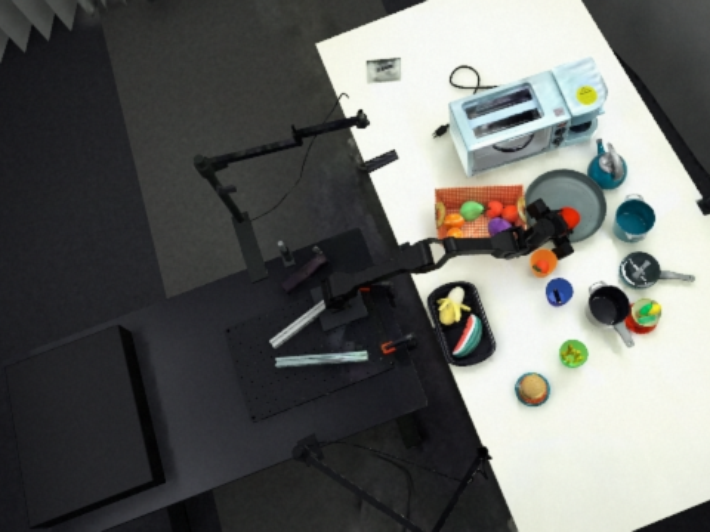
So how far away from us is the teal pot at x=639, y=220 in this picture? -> 2.07 m
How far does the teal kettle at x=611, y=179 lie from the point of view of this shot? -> 2.07 m
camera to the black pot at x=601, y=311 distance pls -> 1.99 m
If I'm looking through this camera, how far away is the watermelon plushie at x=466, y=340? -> 1.98 m
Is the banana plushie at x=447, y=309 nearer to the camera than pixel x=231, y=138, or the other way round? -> The banana plushie at x=447, y=309
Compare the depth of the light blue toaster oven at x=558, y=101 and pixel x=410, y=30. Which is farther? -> Pixel x=410, y=30
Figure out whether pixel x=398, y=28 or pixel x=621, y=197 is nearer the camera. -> Pixel x=621, y=197
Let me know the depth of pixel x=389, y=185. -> 2.24 m
